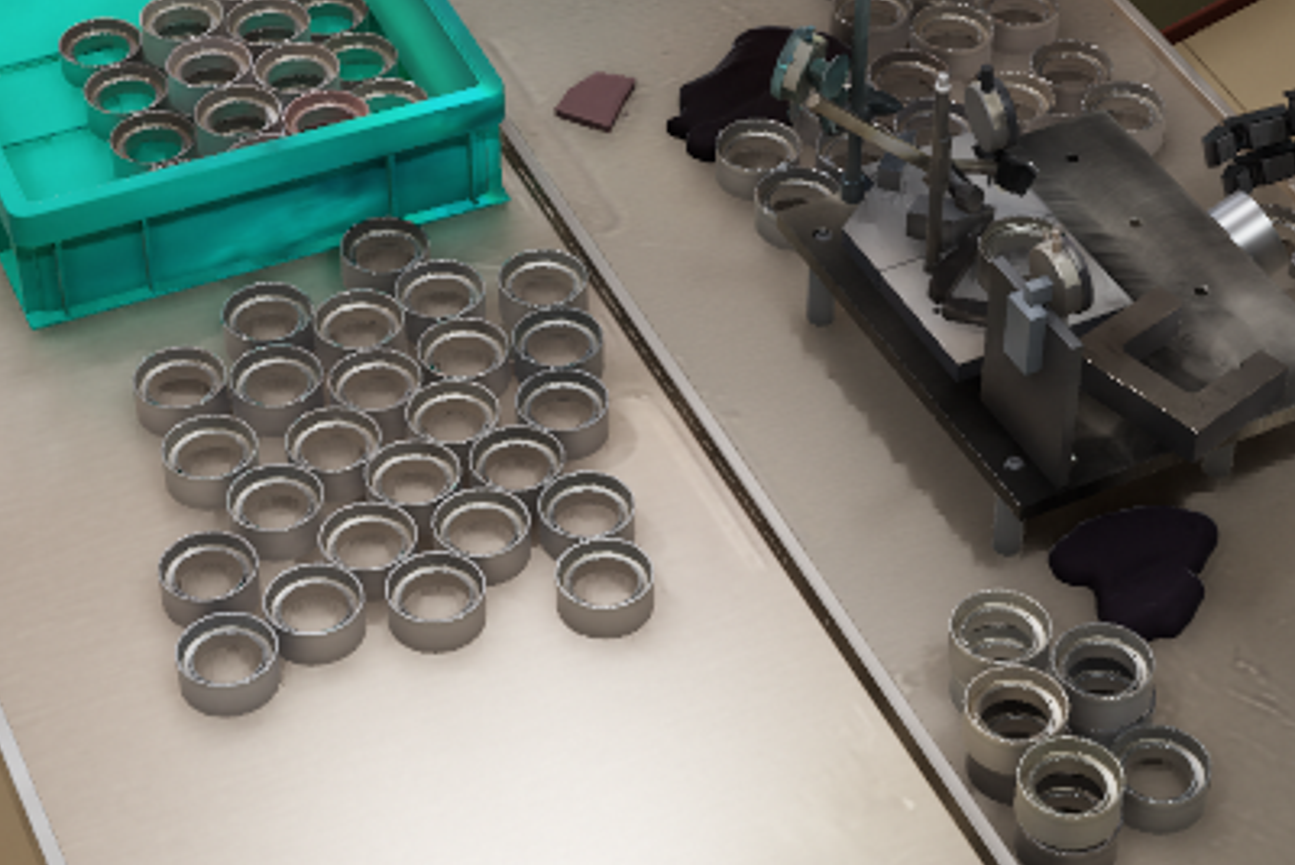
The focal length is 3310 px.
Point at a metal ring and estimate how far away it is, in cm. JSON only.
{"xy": [529, 396], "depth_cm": 249.4}
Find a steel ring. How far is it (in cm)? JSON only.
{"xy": [273, 302], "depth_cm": 257.0}
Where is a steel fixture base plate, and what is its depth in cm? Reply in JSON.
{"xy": [943, 202], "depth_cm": 244.9}
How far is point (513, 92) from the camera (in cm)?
281.7
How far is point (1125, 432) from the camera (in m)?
2.385
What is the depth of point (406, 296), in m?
2.579
